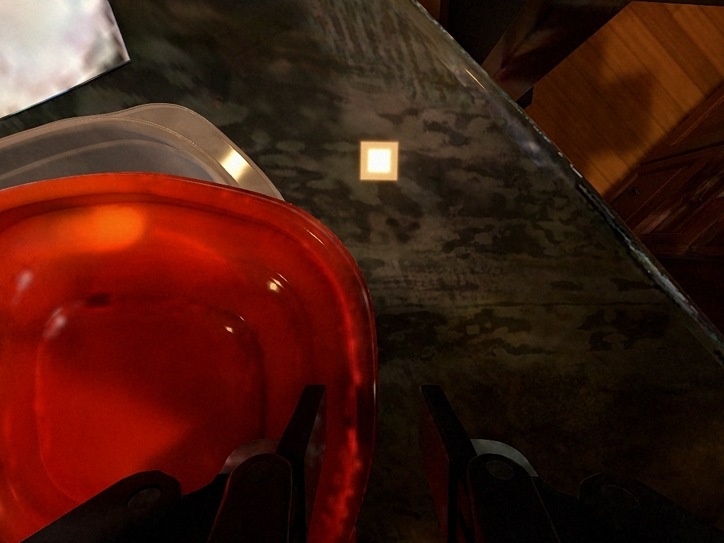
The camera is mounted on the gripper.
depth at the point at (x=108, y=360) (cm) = 10.7
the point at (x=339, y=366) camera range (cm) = 11.4
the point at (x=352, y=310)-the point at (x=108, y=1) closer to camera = point at (x=352, y=310)
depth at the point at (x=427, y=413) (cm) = 9.0
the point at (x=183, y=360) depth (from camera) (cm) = 10.7
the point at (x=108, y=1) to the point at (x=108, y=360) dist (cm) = 21.2
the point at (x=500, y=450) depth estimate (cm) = 7.5
